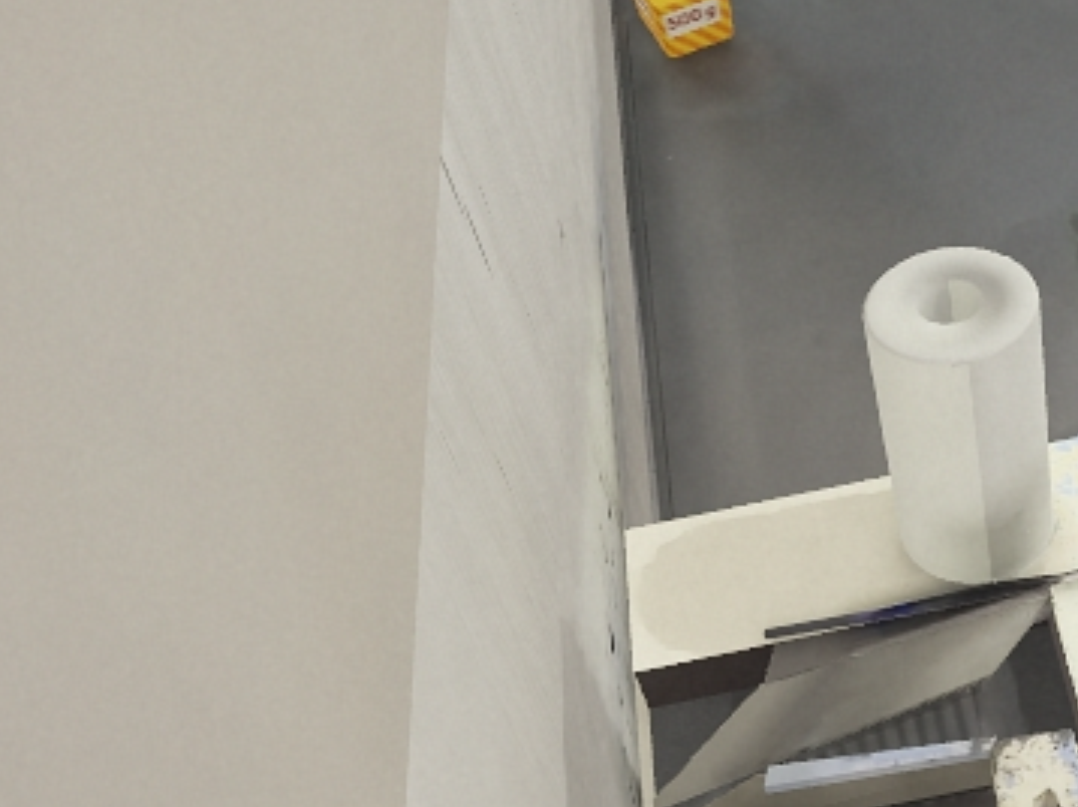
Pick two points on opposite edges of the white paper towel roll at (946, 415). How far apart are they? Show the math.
Physical size ≈ 9.7 cm
Endpoints: (879, 420), (1044, 410)
Size in the image = √((1044 - 879)² + (420 - 410)²) = 165 px
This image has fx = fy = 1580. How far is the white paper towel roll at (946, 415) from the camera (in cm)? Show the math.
Distance from the camera = focal length · physical size / size in the image = 1580 · 9.7 / 165 = 92.9 cm
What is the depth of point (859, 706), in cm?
98.9
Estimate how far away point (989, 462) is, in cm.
92.4
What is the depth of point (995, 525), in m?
0.96
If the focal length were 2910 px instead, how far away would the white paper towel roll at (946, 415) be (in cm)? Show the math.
Distance from the camera = focal length · physical size / size in the image = 2910 · 9.7 / 165 = 171.1 cm
